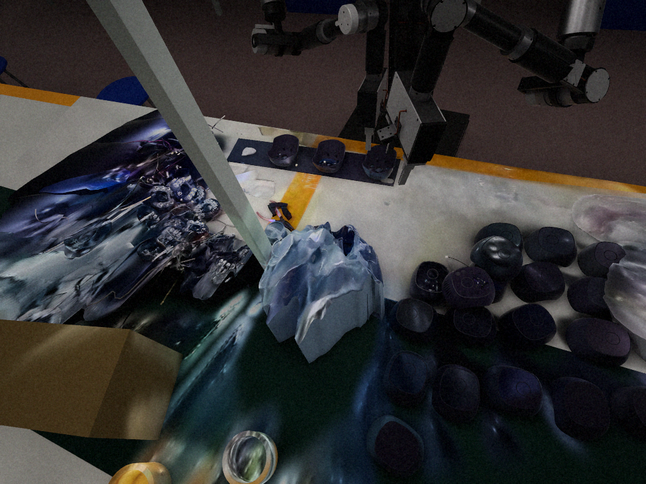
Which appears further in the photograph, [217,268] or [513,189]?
[513,189]

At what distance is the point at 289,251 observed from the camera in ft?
2.495

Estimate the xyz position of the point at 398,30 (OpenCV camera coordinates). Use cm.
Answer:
(26.6, -74.6, 124.3)

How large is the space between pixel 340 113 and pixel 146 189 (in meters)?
1.571

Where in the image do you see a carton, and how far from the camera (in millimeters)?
[140,386], 660 millimeters

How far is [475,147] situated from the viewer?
1933mm

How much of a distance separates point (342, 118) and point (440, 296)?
5.597 ft

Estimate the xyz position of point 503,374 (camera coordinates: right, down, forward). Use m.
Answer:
(0.333, 0.246, 0.653)

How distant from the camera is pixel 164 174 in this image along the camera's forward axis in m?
0.959

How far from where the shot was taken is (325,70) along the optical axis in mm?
2469

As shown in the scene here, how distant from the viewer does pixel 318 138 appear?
1088 millimetres

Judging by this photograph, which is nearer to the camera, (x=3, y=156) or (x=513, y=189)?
(x=513, y=189)

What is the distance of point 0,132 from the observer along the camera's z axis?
4.429 ft

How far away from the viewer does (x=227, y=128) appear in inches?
46.19

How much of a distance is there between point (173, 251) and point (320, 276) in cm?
38.1

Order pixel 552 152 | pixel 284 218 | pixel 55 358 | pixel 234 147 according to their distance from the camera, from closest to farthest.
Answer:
pixel 55 358
pixel 284 218
pixel 234 147
pixel 552 152

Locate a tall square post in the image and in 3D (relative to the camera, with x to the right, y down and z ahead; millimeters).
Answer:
[149, 45], at (-187, -211, 379)

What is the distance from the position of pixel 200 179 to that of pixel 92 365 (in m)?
0.583

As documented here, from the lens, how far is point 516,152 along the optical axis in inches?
73.89
